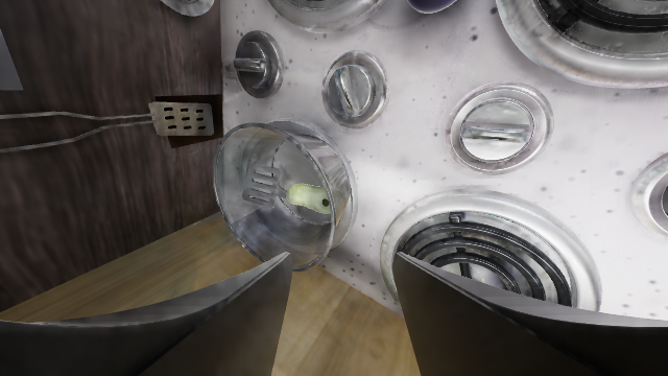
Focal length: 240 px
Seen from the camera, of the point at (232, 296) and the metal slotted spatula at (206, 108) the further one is the metal slotted spatula at (206, 108).
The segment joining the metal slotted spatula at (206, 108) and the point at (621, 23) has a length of 266 millimetres.
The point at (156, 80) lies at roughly 194 millimetres from the camera.
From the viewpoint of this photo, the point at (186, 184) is 253 millimetres away.
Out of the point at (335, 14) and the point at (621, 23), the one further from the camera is the point at (335, 14).
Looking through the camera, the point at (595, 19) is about 100 millimetres away.
